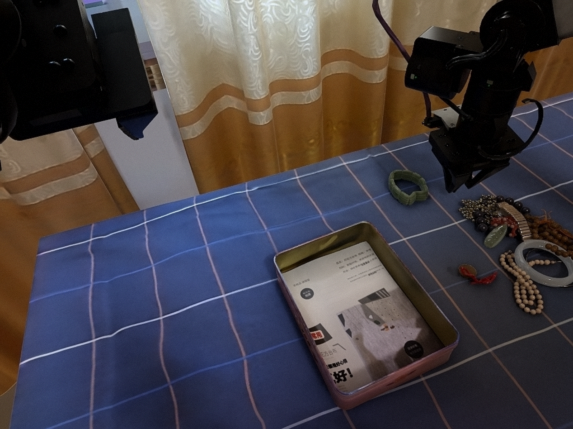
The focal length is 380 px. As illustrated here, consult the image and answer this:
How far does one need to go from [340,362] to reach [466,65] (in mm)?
373

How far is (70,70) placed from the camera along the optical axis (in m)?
0.170

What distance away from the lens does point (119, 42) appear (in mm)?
199

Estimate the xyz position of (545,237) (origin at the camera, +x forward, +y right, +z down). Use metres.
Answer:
(0.552, 0.379, 0.033)

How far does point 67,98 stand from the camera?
17.1 cm

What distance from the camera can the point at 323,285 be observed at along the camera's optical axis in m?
0.531

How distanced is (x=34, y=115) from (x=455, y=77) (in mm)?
428

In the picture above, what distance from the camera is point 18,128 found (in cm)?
17.7

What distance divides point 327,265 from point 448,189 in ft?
0.715

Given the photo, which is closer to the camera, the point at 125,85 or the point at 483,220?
the point at 125,85

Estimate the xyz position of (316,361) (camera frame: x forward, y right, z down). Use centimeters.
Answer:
(45.9, 3.6, 17.9)

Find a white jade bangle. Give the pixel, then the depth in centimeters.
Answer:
(529, 244), 53.2 centimeters

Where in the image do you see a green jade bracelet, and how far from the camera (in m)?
(411, 198), 0.614 m

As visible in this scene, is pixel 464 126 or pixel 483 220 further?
pixel 483 220

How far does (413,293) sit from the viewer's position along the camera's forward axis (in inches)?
19.32

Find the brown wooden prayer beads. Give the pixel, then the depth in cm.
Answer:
(550, 225), 55.5 cm

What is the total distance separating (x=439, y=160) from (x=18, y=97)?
47.1cm

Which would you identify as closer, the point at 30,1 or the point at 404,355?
the point at 30,1

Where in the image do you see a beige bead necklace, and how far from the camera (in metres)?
(522, 273), 0.500 metres

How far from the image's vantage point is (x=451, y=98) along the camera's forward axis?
1.535ft

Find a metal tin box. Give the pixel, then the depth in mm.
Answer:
(318, 245), 544 mm

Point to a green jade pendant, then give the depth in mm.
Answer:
[489, 241], 551 mm

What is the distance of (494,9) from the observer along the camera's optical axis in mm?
364
